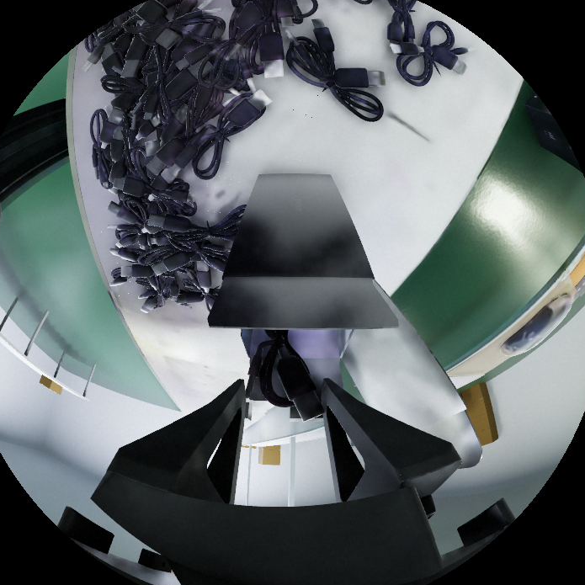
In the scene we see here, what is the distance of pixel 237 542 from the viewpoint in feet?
0.07

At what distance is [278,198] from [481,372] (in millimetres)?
930

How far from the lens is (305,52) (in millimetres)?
81

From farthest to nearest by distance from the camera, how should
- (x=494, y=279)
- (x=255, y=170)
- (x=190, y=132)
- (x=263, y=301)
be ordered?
(x=494, y=279) → (x=255, y=170) → (x=190, y=132) → (x=263, y=301)

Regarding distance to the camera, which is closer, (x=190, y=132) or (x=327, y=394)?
(x=327, y=394)

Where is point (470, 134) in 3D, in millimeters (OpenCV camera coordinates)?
(152, -133, 111)

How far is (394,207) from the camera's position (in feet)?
0.57

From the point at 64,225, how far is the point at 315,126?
5.724ft

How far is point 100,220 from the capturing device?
17.1cm

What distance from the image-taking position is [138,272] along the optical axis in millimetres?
203

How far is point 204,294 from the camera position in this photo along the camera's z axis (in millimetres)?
242

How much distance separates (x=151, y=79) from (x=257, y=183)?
116mm

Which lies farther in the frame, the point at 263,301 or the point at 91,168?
the point at 91,168

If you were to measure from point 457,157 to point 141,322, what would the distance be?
472 millimetres

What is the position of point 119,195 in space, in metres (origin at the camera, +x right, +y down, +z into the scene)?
(-0.160, -0.091, 0.149)

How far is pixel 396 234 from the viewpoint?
0.644 feet

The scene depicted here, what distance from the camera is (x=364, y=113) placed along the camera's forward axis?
0.12 m
